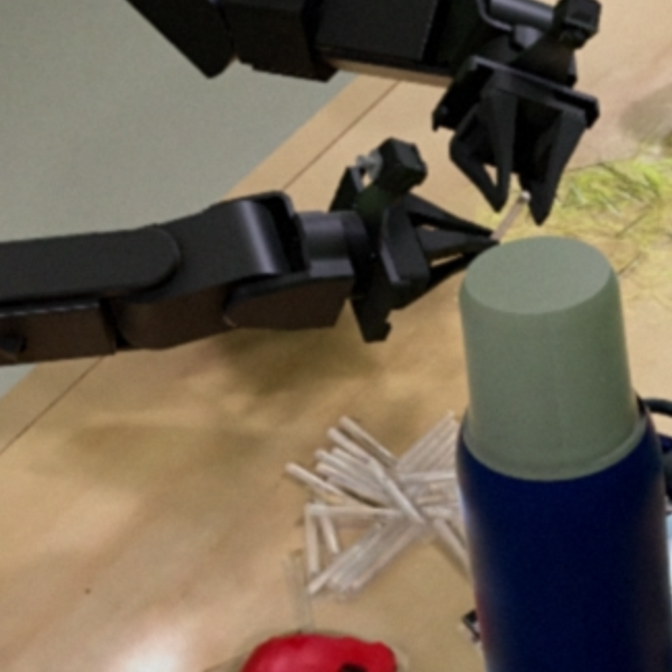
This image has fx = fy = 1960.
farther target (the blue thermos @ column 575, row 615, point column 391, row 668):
point column 391, row 668
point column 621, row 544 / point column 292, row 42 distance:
71.5 cm
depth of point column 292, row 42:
151.1 cm
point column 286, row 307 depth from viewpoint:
123.5 cm
